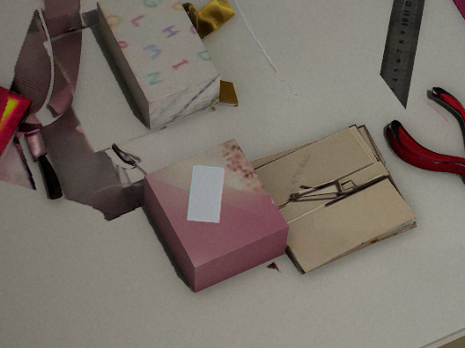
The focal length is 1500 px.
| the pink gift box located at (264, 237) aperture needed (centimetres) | 9 |
